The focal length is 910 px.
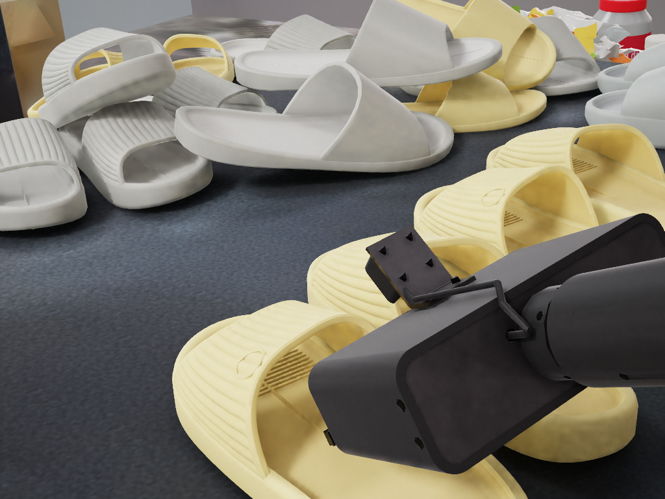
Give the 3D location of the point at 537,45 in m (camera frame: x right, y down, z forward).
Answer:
(0.241, -0.241, 1.068)

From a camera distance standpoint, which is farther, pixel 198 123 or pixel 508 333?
pixel 198 123

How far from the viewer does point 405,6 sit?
94.9 centimetres

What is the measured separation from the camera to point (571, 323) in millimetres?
311

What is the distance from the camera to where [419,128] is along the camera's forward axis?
2.836 ft

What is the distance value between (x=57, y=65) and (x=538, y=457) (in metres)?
0.60

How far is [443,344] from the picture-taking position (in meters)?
0.33

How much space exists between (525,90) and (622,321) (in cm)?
78.6

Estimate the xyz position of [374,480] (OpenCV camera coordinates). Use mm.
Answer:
(20, 111, 435)

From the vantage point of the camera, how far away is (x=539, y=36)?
107.3 centimetres

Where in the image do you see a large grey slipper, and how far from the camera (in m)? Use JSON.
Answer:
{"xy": [347, 135], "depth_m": 0.817}

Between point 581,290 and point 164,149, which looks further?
point 164,149

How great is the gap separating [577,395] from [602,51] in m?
0.91

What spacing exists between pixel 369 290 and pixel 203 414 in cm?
13.1

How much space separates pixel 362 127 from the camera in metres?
0.82

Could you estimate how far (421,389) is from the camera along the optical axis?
0.32 m

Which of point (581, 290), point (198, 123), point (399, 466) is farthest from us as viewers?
point (198, 123)

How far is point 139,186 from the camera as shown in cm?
79.3
